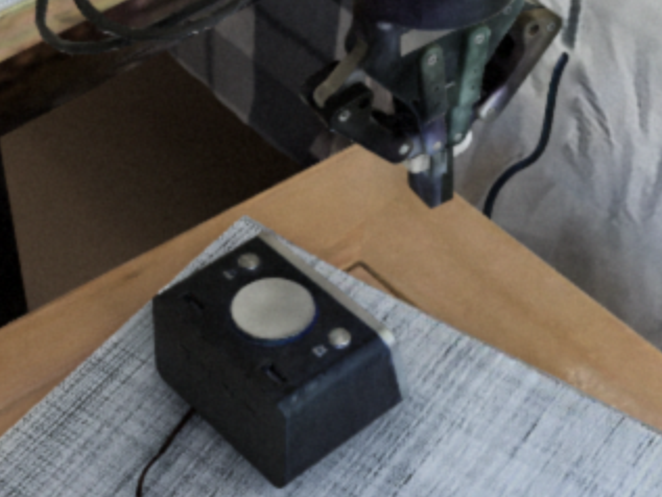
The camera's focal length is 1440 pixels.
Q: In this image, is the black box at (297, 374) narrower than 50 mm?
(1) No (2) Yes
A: (1)
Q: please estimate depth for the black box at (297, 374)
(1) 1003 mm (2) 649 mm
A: (2)
